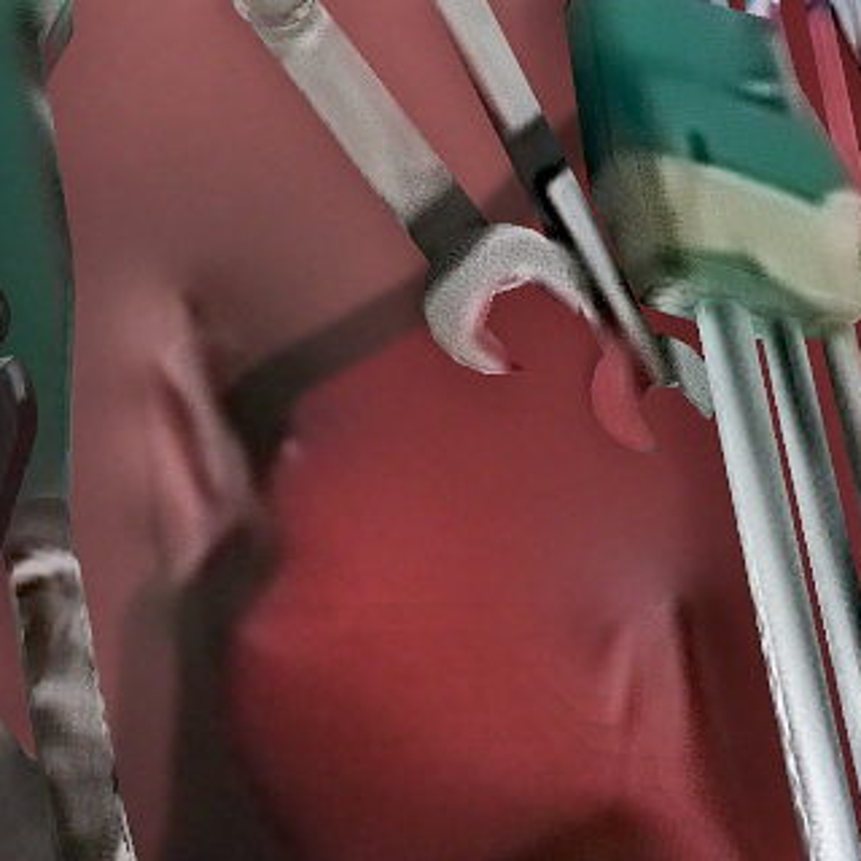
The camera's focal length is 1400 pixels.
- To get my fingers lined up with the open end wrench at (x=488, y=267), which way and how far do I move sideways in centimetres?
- 0.2 centimeters left
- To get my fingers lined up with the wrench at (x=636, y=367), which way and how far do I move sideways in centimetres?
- 2.5 centimeters right
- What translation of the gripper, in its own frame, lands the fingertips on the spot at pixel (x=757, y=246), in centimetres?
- 4.6 centimeters right; 3.9 centimeters down; 10.9 centimeters forward
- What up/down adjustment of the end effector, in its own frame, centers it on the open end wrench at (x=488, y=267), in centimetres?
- 4.5 centimeters down
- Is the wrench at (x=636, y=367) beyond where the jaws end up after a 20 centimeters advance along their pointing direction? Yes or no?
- no
